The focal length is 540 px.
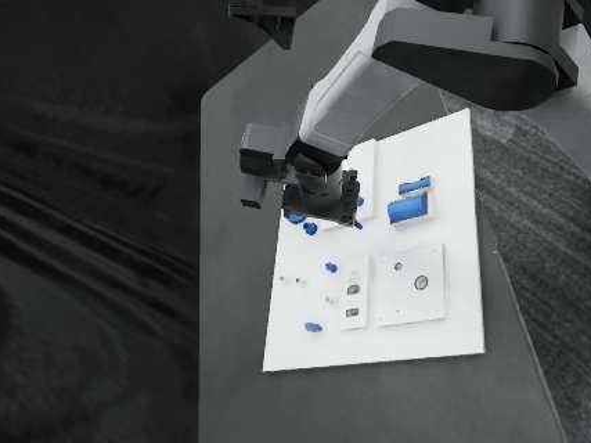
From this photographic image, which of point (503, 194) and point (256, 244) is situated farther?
point (503, 194)

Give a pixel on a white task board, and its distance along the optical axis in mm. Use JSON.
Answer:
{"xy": [381, 313], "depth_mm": 790}

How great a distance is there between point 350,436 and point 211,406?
310 millimetres

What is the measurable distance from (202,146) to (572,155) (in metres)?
1.02

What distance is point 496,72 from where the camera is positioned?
0.36 metres

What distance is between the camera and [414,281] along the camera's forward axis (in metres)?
0.78

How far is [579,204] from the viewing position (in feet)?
4.71

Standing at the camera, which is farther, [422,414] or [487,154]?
[487,154]

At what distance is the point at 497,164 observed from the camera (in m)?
1.65

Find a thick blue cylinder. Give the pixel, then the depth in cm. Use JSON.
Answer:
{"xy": [400, 208], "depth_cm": 81.4}

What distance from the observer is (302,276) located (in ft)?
3.08

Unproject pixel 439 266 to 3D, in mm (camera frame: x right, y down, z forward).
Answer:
(202, 63, 757)

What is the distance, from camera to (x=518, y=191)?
1.57 m

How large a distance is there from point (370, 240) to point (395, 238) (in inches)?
1.85

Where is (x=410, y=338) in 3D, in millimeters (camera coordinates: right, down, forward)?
(160, 163, 753)

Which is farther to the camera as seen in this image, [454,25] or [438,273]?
[438,273]

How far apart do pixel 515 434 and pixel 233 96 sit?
1010mm

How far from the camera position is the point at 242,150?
2.092ft

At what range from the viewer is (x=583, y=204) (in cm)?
142.8
